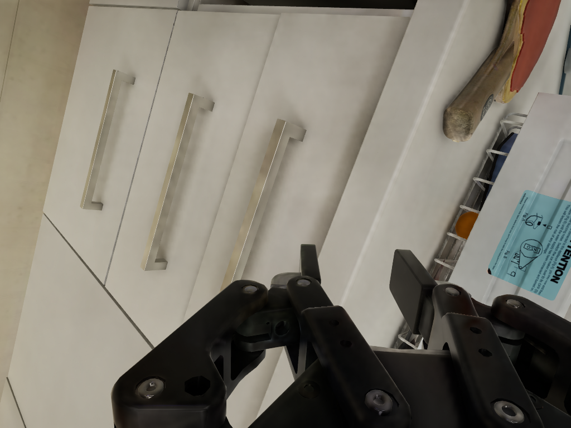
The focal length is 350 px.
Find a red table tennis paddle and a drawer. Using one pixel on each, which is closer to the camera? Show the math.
Red table tennis paddle: pixel (476, 100), depth ~ 27.2 cm
Drawer: pixel (114, 80), depth ~ 55.7 cm
Comparison: 27.2 < 55.7
Closer: red table tennis paddle
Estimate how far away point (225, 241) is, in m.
0.405
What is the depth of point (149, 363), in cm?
8.2
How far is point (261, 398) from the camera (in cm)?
35.4
